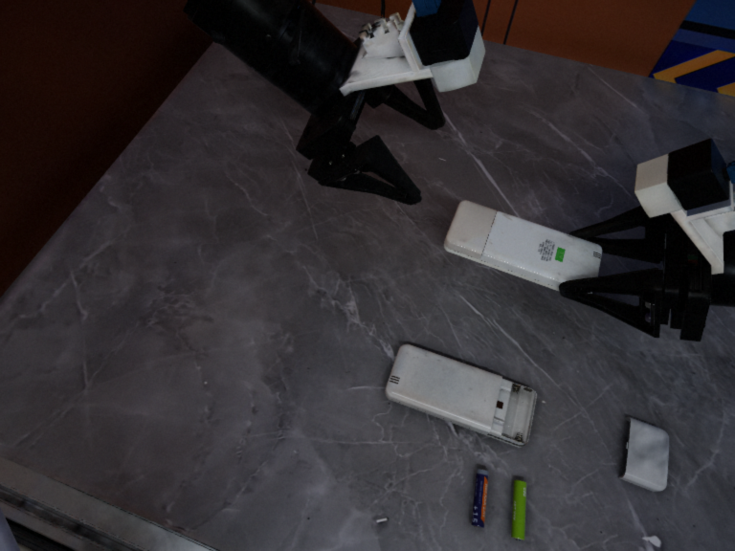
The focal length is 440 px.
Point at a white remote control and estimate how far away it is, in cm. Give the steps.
Location: (509, 415)
Endpoints: (392, 368), (532, 420)
Size in the image = sqrt((532 - 392)^2 + (420 - 368)^2) = 149 px
Actual size ≈ 13.0 cm
Depth = focal length * actual size / size in the image = 440 * 13.0 / 149 = 38.4 cm
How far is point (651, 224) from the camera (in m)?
0.365
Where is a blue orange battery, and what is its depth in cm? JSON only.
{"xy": [481, 503], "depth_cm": 35.2}
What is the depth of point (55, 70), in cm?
45.7
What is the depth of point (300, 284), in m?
0.456
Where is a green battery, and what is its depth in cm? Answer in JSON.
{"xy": [519, 506], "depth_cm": 35.1}
